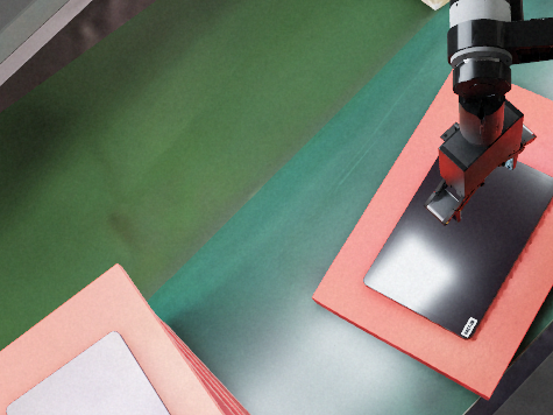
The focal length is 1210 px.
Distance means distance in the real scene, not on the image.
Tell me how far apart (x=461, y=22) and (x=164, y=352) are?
21.94 inches

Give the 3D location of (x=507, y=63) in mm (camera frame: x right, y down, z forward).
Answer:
(226, -141, 1180)

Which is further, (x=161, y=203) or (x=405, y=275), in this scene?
(x=161, y=203)

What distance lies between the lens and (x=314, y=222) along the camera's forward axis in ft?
5.596

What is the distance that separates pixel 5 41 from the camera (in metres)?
1.023

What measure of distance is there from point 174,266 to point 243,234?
11.0cm

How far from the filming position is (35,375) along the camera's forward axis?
4.885 feet

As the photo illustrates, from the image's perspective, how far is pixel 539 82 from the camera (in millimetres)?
1708

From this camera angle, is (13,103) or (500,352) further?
(13,103)

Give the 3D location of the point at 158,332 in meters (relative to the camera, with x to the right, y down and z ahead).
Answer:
(-0.143, 0.152, 1.473)

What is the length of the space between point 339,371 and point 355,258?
0.155m

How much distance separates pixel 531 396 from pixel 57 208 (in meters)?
1.010

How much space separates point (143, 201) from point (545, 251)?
0.586m

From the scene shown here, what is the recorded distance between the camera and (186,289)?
1711 mm

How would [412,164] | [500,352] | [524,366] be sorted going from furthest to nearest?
[524,366], [412,164], [500,352]

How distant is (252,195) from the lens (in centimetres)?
174.5

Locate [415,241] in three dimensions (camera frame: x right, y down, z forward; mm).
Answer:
(187, 46, 1628)

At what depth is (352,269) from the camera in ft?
5.393

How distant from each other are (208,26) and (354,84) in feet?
0.847

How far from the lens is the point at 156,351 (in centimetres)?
146.5

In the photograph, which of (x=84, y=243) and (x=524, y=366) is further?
(x=524, y=366)

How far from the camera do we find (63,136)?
1852 mm

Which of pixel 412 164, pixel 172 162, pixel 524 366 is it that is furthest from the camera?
pixel 524 366
